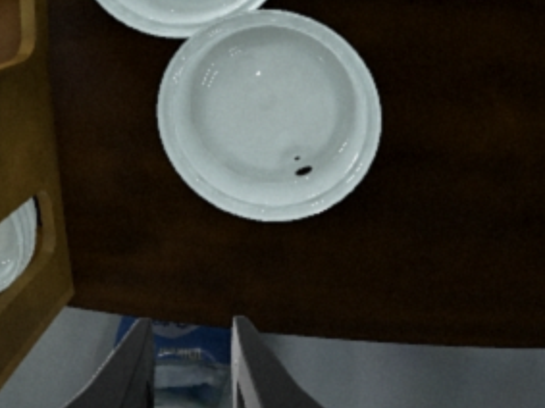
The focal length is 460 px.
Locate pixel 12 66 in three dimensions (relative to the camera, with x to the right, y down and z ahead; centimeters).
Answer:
(-11.0, -6.2, 17.3)

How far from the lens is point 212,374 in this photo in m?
0.99

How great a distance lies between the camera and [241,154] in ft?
0.68

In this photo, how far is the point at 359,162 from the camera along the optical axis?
0.19m

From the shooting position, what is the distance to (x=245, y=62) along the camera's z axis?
0.619 feet

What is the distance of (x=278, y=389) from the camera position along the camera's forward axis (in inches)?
2.81

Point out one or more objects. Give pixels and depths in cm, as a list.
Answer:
- white cup lid (232, 154): 20.9 cm

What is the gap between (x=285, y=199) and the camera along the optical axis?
0.681 ft

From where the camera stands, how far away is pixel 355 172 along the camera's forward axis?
7.73 inches

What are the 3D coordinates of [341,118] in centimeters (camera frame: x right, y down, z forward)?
(3.1, -3.7, 19.8)

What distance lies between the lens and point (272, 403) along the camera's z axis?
6.7 cm
